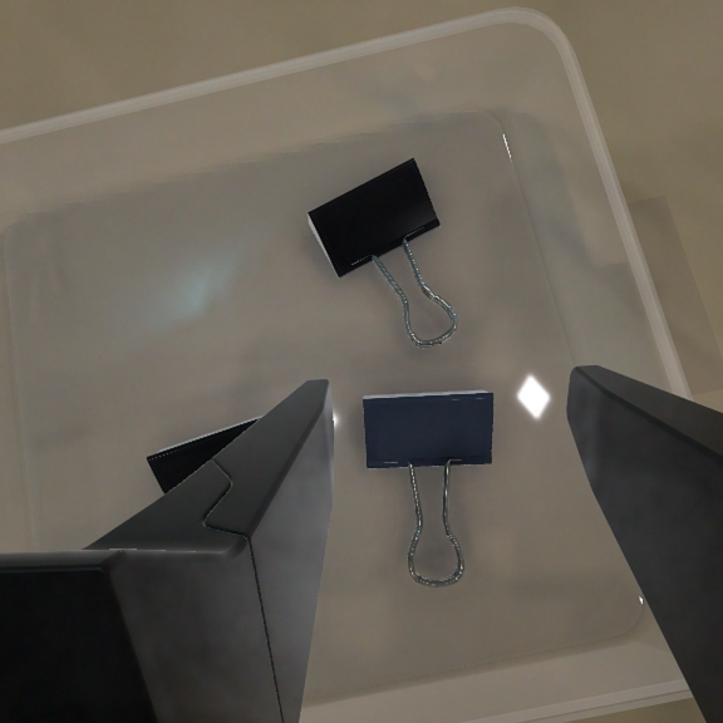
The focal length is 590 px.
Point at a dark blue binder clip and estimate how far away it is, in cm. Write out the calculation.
Location: (419, 424)
Opposite edges: (428, 393), (428, 587)
Size in pixels = 587 - 393 = 194 px
Physical size ≈ 4.8 cm
Depth = focal length × physical size / size in pixels = 590 × 4.8 / 194 = 14.6 cm
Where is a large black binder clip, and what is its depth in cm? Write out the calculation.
Location: (392, 221)
Opposite edges: (358, 186), (440, 344)
Size in pixels = √((440 - 358)² + (344 - 186)²) = 178 px
Physical size ≈ 4.7 cm
Depth = focal length × physical size / size in pixels = 590 × 4.7 / 178 = 15.6 cm
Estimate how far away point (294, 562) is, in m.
0.073
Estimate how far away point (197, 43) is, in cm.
18.9
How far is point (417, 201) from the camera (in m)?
0.161
